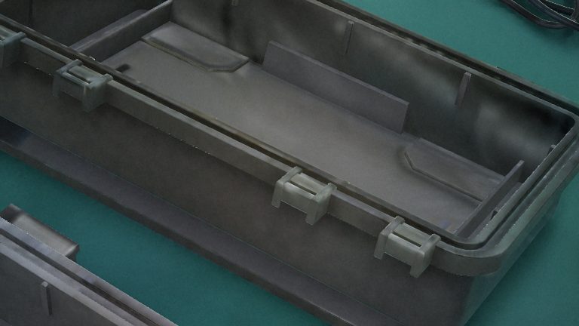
Work out how far pixel [277, 46] is from pixel [371, 287]. (Unit: centimetres) 11.7 cm
Is pixel [277, 46] less than 31 cm out from the lens? (Y/N) N
Determine whether pixel [371, 287] or pixel [286, 50] is closer to the camera. pixel [371, 287]
Seen from the camera, which is farther off, pixel [310, 129] or pixel [415, 225]? pixel [310, 129]
Let me know the depth of pixel [41, 35]. (Unit: centimetres) 38.7 cm
Camera distance of pixel [335, 99], in centimetres? 44.4 cm
